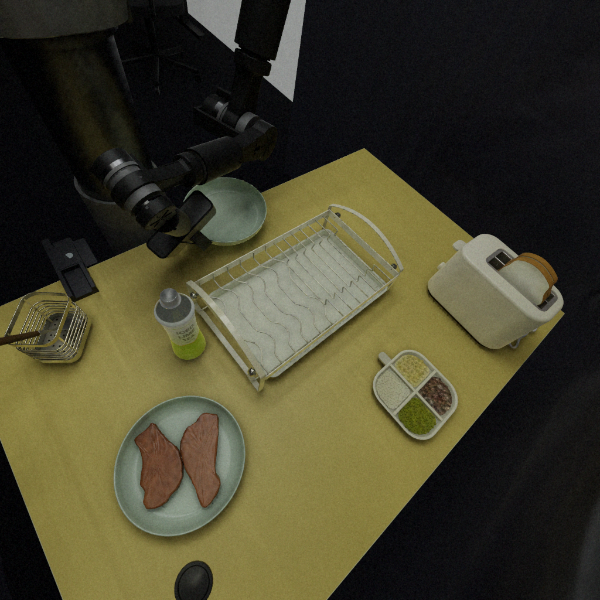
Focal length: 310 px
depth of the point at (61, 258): 26 in
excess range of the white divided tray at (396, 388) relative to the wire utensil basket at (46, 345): 5 in
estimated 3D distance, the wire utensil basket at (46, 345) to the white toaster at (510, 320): 34 in
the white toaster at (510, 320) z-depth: 25 in
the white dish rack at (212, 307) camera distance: 21 in
